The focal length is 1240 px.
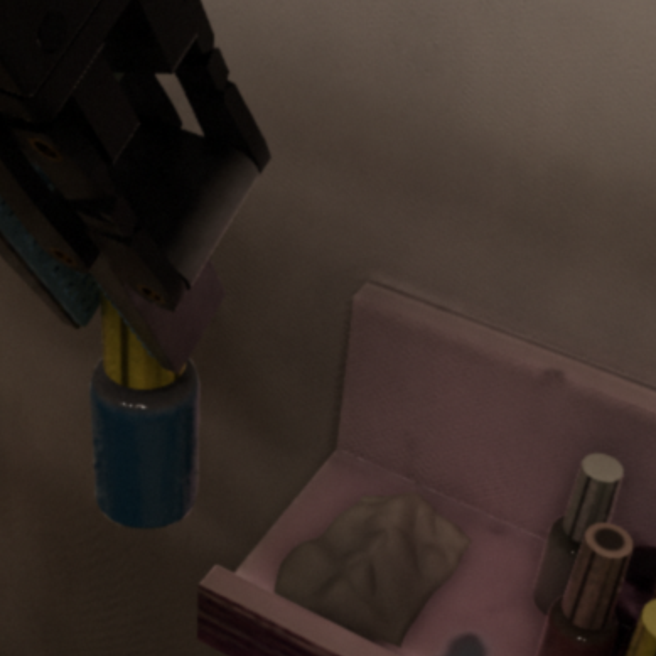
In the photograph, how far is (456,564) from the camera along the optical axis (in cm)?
54.1

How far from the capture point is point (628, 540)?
17.76 inches

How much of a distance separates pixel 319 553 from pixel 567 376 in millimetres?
129

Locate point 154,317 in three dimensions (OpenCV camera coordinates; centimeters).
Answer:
(-3.8, -0.2, 26.6)

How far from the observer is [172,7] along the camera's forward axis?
18.5cm

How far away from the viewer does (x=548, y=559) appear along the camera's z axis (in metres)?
0.509

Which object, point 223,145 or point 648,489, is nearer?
point 223,145

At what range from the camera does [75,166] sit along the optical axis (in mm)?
181

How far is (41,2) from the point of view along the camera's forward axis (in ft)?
0.509

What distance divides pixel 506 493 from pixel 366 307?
4.14 inches

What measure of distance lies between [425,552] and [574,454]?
0.250ft

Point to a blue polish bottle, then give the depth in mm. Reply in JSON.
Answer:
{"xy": [152, 484], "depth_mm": 319}

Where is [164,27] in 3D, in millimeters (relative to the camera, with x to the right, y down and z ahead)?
(-25, -45, 185)

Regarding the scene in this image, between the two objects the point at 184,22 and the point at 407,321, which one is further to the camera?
the point at 407,321

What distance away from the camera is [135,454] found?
0.312 metres

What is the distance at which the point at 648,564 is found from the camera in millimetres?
484

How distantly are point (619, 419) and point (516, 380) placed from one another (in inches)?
1.75

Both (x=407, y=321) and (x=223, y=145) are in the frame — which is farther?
(x=407, y=321)
